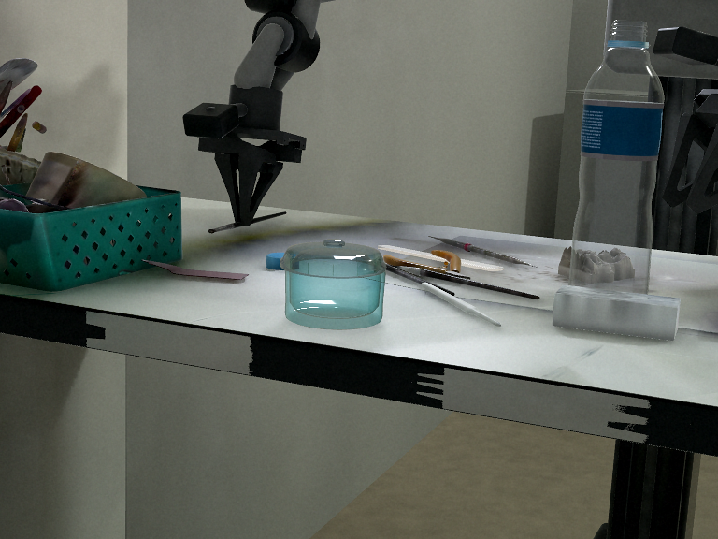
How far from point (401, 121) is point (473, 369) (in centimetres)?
166.1

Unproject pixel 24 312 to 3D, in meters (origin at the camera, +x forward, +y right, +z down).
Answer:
(0.835, -0.253, 0.032)

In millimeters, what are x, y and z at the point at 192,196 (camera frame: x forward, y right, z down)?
(1589, -242, -105)

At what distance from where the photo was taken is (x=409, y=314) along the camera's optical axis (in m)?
0.835

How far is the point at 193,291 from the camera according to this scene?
883mm

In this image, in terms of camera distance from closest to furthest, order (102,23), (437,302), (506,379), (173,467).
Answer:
(506,379) → (437,302) → (102,23) → (173,467)

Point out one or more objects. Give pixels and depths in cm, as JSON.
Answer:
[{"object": "clear water bottle", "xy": [613, 241], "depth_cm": 82.7}, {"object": "clear domed lid", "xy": [337, 266], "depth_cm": 76.6}]

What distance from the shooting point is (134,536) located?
1.555 meters

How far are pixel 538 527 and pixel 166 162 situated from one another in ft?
3.791

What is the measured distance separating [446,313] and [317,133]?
1141 millimetres

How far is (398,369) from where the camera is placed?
0.717 meters

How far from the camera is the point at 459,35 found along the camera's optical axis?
2.592 metres

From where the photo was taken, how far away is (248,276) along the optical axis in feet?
3.111

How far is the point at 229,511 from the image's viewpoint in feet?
5.935

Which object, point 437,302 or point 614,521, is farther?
point 614,521

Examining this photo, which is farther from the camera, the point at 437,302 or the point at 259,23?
the point at 259,23

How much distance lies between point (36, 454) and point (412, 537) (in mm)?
1020

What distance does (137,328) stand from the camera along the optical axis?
2.879 ft
